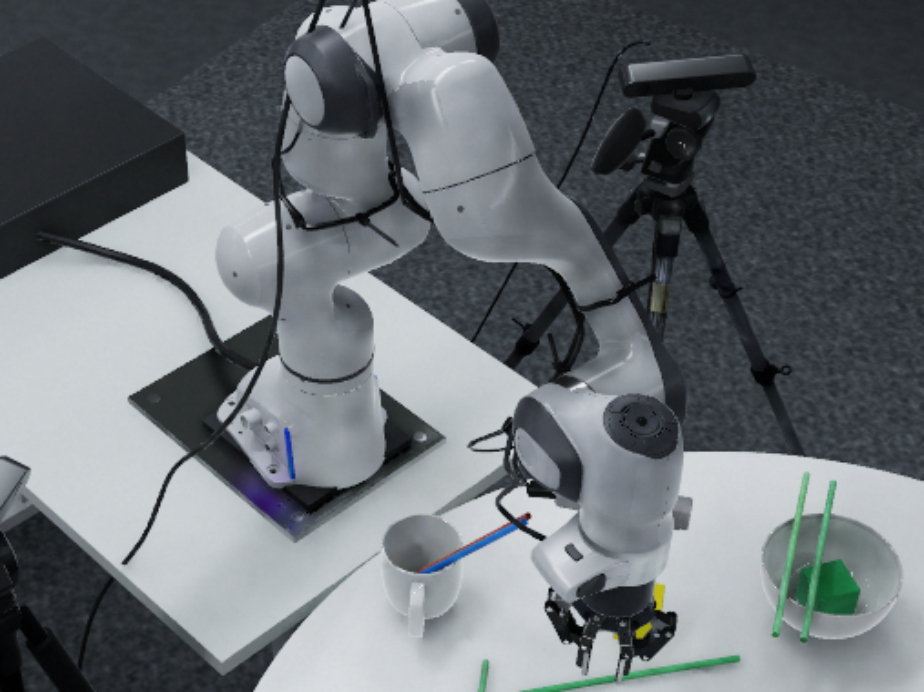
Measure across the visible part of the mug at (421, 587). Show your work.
Real size ~ 14.2 cm
Edges: (421, 513), (421, 636)
Size in pixels = 636 - 513 = 123 px
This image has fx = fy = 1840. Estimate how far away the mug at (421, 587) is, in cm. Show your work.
Distance from the camera = focal length * real size / size in pixels = 1840 * 14.2 / 123 = 212.4 cm
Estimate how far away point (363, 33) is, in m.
1.701
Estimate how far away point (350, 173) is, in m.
1.903
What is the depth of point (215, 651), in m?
2.061
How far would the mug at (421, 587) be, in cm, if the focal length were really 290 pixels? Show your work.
Distance from the camera = focal length * real size / size in pixels = 290 * 14.2 / 123 = 33.5 cm
